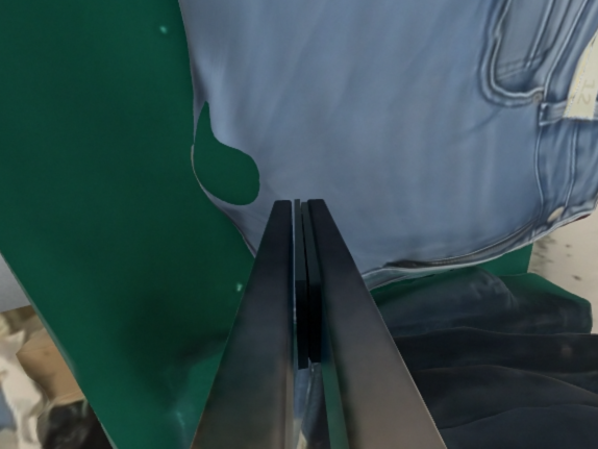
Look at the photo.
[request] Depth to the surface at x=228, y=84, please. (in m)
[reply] 0.144 meters
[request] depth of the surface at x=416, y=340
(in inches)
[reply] 7.6 inches
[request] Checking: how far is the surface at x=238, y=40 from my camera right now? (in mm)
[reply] 135 millimeters
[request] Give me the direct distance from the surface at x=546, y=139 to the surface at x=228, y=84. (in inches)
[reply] 8.5 inches
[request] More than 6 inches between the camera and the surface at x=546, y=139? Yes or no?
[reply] yes
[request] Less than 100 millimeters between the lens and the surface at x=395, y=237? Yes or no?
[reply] no
